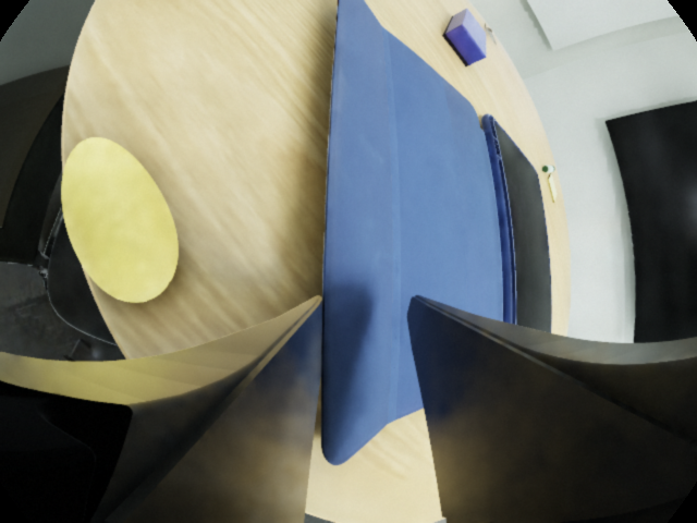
farther of the purple block seen at (460,29) and the yellow chip seen at (119,235):
purple block
the point at (489,86) ↔ the purple block seen at (460,29) distance (mm):
115
lens-to-point at (604,192) distance (mm):
1085
the yellow chip seen at (119,235)–the point at (604,192) distance (mm):
1842
the point at (436,266) vs the point at (489,86) farther:
point at (489,86)
how much farther the point at (223,20) is than the point at (435,329) (mm):
23
